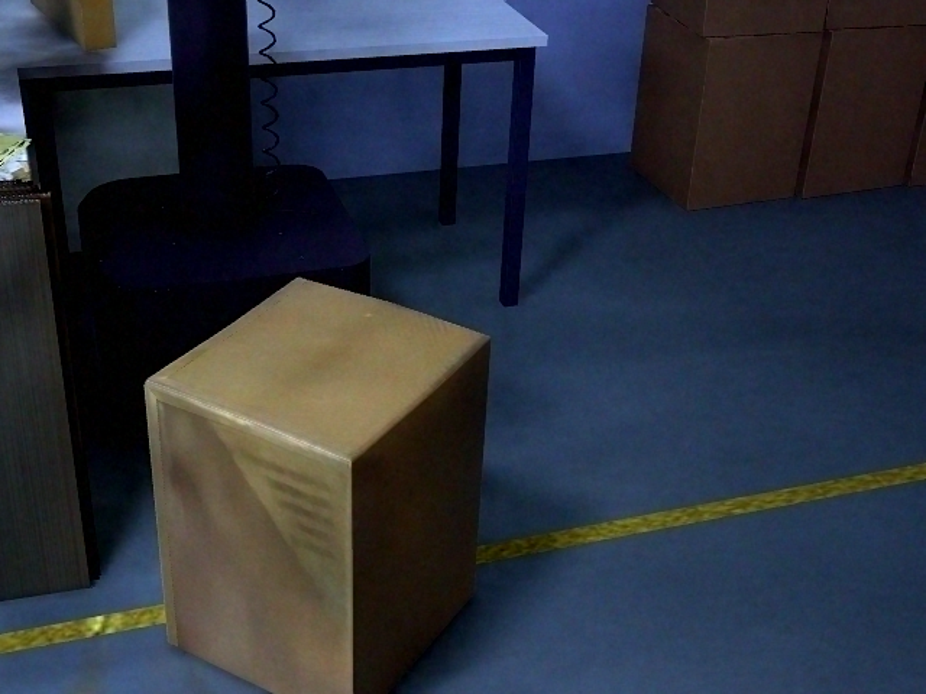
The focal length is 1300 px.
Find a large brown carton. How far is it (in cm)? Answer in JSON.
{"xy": [291, 405], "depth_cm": 197.7}
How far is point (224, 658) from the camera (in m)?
2.226
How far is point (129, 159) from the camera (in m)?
3.526
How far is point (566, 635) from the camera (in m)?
2.360
